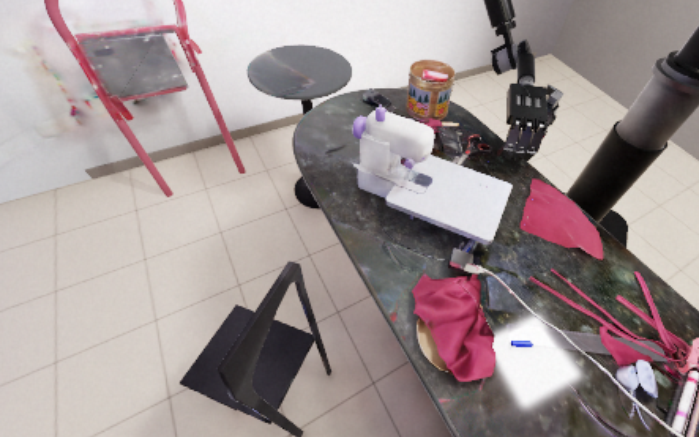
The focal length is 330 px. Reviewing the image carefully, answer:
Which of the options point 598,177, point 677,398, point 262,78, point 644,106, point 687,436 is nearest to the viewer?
point 687,436

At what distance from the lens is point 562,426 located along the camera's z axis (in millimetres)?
502

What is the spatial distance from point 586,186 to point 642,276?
42.5 centimetres

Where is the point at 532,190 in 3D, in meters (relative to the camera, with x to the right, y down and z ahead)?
(0.527, -0.083, 0.843)

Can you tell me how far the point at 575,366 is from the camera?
1.834ft

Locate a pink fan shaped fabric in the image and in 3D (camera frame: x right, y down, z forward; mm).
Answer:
[578,231], at (603, 30, 752)

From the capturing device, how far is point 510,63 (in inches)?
37.24

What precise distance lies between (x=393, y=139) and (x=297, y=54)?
3.408 feet

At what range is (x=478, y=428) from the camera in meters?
0.518

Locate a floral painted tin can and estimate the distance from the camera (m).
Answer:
[433, 100], 1.008 m

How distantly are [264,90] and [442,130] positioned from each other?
0.751m

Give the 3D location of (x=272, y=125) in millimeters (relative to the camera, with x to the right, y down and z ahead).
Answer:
(-482, -643, 2409)

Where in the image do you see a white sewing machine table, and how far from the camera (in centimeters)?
(464,215), 72.7 centimeters

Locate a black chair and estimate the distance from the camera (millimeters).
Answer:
(245, 354), 608 millimeters

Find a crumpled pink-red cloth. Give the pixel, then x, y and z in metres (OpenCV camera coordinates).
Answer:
(467, 360), at (0.229, 0.265, 0.568)

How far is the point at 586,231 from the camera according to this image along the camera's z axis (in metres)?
0.752

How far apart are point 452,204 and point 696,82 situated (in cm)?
65.8

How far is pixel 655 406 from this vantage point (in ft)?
1.643

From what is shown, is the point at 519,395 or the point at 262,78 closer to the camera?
the point at 519,395

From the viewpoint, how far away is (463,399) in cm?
54.8

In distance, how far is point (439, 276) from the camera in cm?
70.7

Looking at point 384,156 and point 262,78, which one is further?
point 262,78
